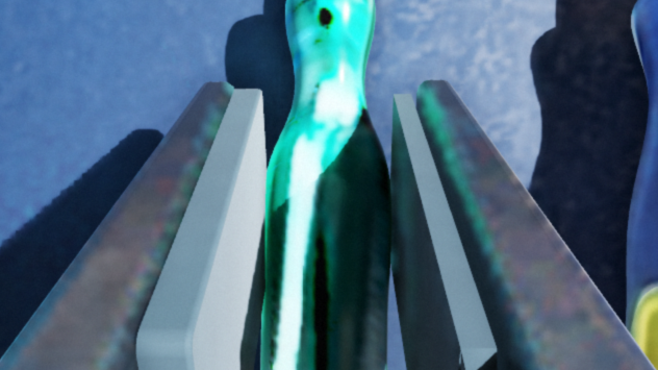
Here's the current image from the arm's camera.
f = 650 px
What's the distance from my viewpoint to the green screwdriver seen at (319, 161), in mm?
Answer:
72 mm.
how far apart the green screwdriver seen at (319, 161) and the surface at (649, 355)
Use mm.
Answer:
43 mm.
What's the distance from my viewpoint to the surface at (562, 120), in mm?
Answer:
90 mm.
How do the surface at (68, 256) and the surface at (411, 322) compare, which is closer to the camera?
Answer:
The surface at (411, 322).
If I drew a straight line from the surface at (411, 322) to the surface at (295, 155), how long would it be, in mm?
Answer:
25 mm.
